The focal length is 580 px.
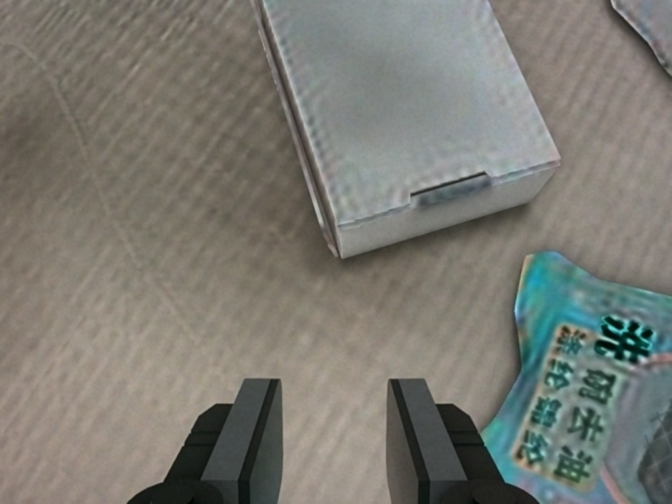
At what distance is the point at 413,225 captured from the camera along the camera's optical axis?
0.243 m

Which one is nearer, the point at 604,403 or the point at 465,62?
the point at 604,403

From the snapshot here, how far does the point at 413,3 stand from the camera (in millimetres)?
250

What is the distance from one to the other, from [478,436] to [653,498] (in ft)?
0.480

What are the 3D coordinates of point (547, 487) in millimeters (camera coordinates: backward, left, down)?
(-209, -75, 84)

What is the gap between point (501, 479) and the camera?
0.085m

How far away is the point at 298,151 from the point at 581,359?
5.41 inches

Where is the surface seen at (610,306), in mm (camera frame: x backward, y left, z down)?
(-239, -112, 22)

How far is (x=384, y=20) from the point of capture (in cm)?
24.8

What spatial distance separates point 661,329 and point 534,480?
0.081 meters

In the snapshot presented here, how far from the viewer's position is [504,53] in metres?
0.243

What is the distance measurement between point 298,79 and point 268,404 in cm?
16.9

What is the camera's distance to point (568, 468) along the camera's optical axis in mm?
209

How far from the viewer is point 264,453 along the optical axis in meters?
0.091

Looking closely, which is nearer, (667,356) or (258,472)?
(258,472)

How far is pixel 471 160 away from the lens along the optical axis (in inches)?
8.98

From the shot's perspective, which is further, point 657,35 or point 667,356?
point 657,35
